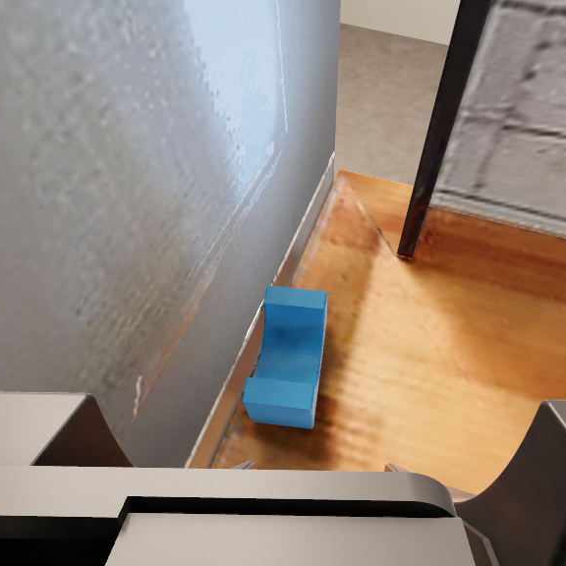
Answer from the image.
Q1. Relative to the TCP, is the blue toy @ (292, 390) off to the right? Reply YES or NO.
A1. NO

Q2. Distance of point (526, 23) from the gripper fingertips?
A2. 0.198 m

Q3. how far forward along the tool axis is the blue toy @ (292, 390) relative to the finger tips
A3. 0.040 m

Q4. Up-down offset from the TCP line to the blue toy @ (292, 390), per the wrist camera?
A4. up by 0.002 m

